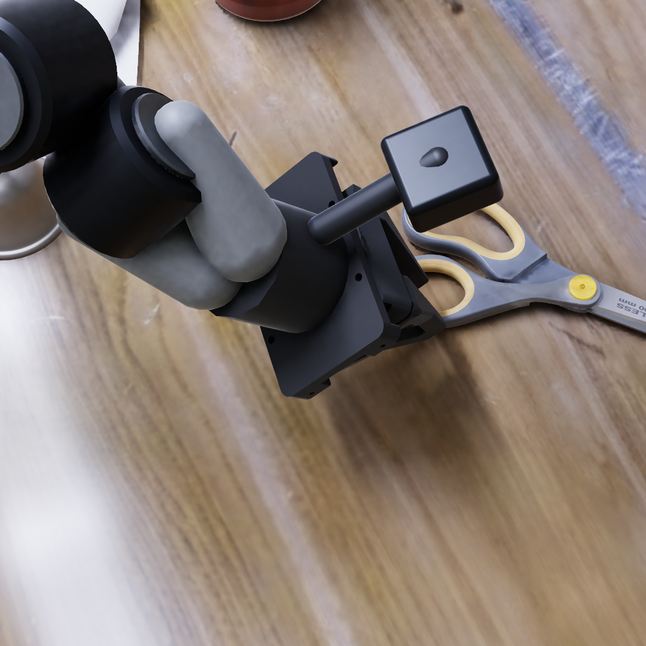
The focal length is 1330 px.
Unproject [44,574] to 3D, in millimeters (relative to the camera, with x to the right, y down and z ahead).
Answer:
(-140, 127, 672)

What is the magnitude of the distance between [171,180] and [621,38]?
14.68 inches

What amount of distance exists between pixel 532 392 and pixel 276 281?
19.1 centimetres

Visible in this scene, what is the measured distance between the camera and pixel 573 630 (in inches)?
25.39

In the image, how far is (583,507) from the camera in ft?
2.20

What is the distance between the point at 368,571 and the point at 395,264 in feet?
0.52

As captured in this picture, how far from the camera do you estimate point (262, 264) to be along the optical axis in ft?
1.86

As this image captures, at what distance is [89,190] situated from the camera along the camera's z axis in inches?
21.21

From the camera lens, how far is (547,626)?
647 mm

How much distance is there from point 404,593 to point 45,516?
188 mm

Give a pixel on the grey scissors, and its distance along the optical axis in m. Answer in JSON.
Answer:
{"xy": [502, 286], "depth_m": 0.716}

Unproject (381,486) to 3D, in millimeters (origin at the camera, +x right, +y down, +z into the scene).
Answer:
(30, 83, 683)

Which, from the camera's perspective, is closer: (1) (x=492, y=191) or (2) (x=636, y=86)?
(1) (x=492, y=191)

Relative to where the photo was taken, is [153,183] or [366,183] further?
[366,183]

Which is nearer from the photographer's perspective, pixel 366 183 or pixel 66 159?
pixel 66 159

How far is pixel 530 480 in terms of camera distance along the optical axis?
680 millimetres

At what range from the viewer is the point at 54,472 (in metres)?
0.70

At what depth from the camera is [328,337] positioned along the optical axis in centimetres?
60.6
